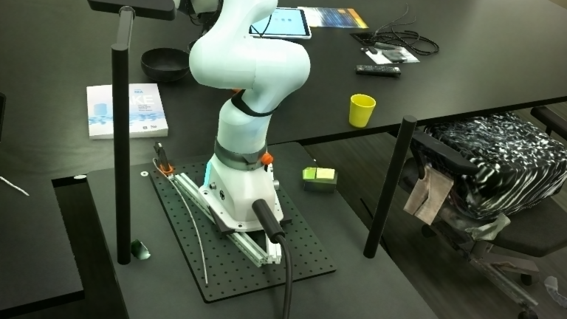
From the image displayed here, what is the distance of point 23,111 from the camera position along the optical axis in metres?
1.684

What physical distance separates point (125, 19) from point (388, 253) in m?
1.697

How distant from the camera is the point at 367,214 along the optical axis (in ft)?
8.828

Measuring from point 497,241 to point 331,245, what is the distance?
33.74 inches

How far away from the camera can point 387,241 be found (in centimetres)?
255.7

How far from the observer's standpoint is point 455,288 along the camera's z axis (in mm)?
2383

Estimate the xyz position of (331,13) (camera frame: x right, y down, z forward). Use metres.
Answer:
(0.212, -0.649, 2.642)

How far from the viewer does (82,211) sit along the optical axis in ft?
8.030

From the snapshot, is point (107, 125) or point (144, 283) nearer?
point (144, 283)

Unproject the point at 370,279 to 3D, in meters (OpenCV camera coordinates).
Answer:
(0.192, 0.264, 1.304)

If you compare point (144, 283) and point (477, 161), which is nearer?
point (144, 283)

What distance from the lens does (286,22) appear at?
2355mm

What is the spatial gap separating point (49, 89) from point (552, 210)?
69.02 inches

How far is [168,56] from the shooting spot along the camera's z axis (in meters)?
2.015

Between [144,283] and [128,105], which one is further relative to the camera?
[144,283]

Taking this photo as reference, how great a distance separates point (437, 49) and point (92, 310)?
5.551 ft

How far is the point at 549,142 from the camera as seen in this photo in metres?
2.023
